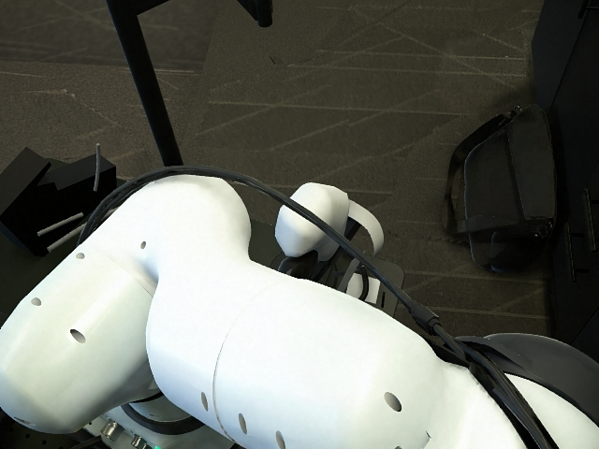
The shoulder bag at pixel (516, 233) has a depth from the camera of 1.7 m.
When pixel (292, 132) and pixel (209, 202) are compared by camera distance, the farther is pixel (292, 132).
Looking at pixel (203, 102) and pixel (395, 345), what sits nearer the lens is pixel (395, 345).
Going straight from the shoulder bag at pixel (516, 233) to pixel (592, 112) covers 0.3 m.
From the lens, pixel (449, 394) is about 0.4 m away.
The camera's distance to pixel (246, 167) comes out to 2.1 m.
